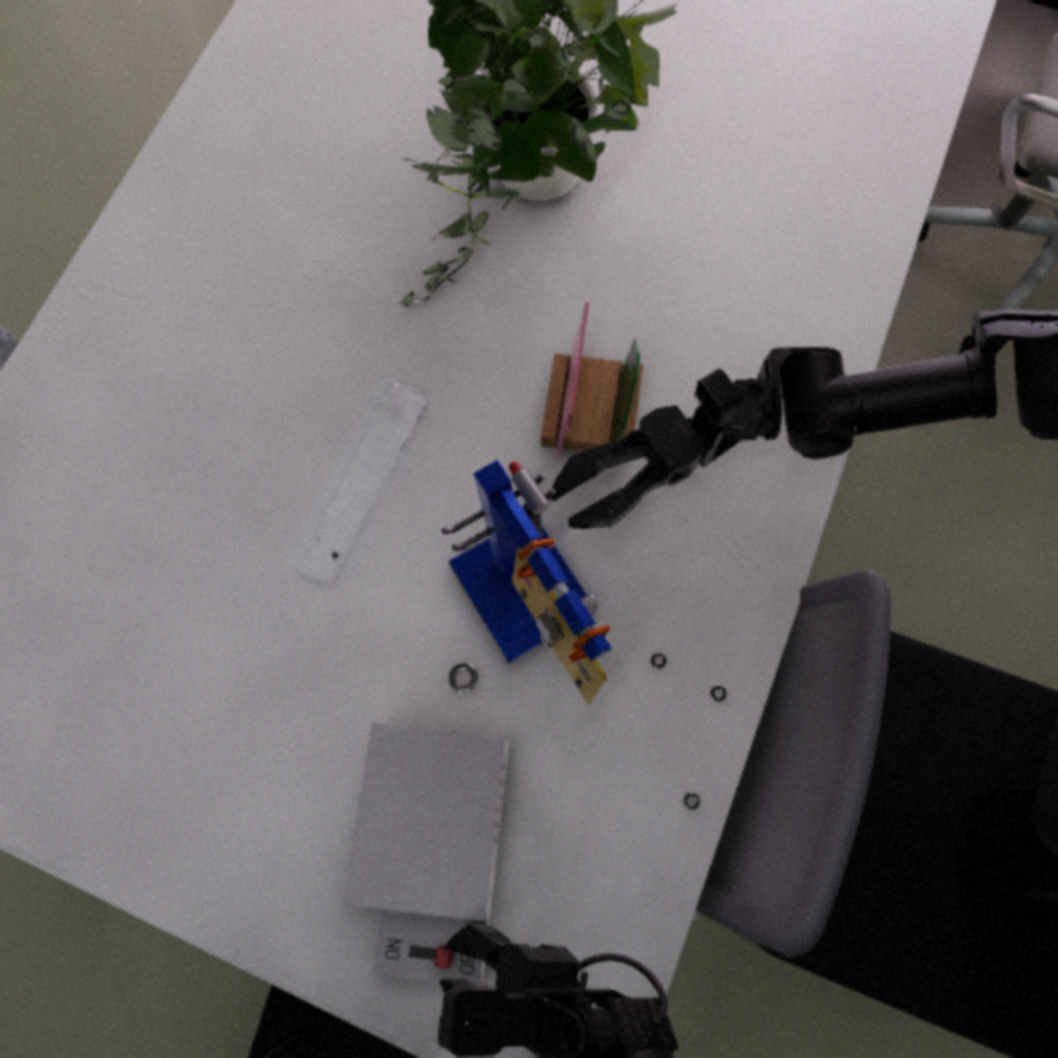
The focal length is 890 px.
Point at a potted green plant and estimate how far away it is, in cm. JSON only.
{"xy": [529, 93], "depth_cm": 109.7}
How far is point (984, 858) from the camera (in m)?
1.347
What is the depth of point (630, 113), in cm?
117.6
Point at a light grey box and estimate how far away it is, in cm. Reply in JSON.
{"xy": [437, 825], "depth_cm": 98.8}
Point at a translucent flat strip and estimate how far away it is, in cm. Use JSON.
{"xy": [336, 533], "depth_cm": 118.9}
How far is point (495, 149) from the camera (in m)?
1.144
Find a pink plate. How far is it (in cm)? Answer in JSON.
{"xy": [584, 321], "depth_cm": 112.8}
